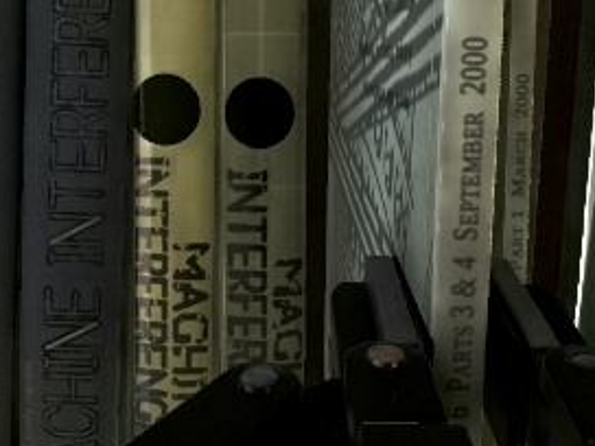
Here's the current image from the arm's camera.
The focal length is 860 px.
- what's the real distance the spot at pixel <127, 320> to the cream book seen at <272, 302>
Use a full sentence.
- distance from the spot at pixel <127, 320> to the cream book seen at <272, 302> is roughly 56 millimeters
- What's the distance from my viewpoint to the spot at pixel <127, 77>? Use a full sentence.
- In camera coordinates, the spot at pixel <127, 77> has a depth of 281 millimeters.
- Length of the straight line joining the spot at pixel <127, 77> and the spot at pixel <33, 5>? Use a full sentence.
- The straight-line distance between the spot at pixel <127, 77> and the spot at pixel <33, 5> is 38 millimeters.
